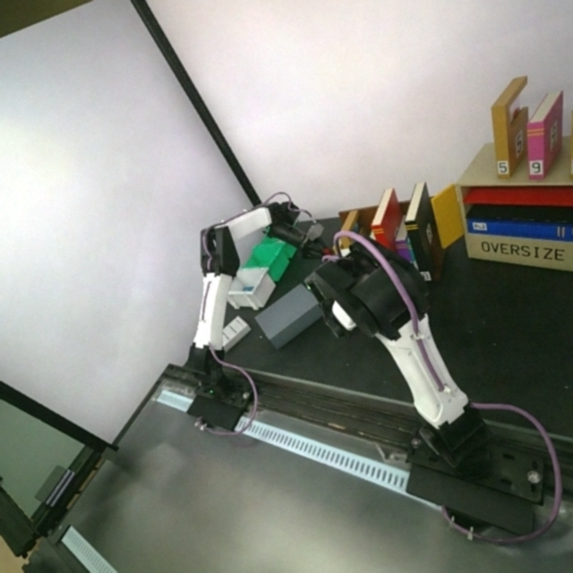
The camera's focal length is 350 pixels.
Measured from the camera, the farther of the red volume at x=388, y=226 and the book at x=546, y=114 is the red volume.
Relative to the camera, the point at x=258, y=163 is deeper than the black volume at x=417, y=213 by 55.5 cm.
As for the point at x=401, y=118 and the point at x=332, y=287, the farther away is the point at x=401, y=118.
